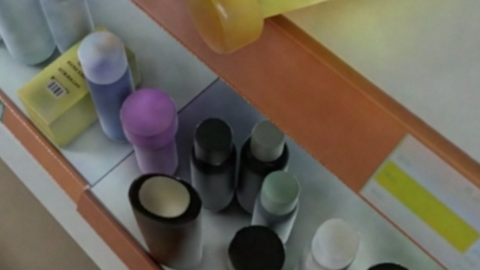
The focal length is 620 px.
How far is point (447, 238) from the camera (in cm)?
25.0
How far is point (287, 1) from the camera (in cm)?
25.1
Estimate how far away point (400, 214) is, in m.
0.260
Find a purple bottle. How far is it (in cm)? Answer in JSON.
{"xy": [159, 120], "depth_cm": 69.7}
